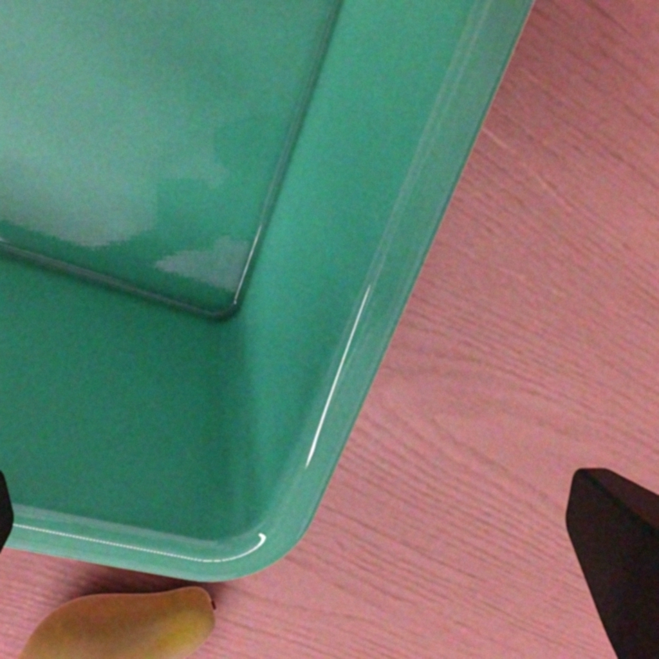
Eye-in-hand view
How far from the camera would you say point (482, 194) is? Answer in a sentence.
Its depth is about 240 millimeters.

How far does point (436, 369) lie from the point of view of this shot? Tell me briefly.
About 265 millimeters from the camera.

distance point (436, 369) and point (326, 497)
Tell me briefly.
Close to 92 millimeters.

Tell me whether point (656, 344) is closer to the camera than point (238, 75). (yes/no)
no

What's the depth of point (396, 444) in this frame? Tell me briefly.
Around 277 millimeters.

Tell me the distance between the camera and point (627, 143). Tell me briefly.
Roughly 240 millimeters.

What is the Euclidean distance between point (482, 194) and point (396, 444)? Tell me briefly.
About 134 millimeters apart.

